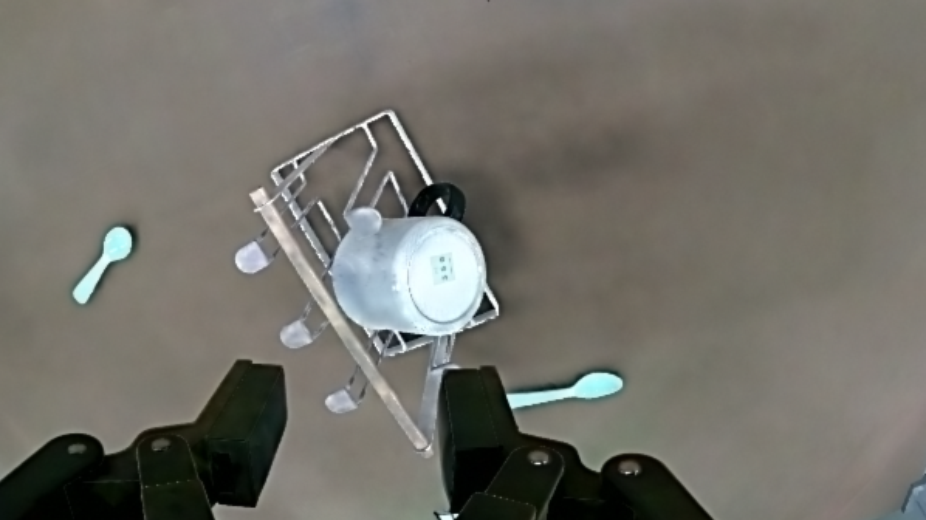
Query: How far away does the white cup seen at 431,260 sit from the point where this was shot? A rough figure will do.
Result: 16 in.
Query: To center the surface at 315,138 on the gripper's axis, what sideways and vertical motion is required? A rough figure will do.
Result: Left by 3 in / up by 3 in.
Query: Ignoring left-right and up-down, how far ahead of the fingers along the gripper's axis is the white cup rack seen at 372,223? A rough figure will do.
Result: 8 in.
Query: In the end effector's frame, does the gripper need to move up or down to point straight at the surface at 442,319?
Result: Down.
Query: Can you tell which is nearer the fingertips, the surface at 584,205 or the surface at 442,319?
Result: The surface at 442,319.
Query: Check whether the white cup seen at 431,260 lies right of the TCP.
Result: Yep.
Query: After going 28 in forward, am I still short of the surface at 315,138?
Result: Nope.
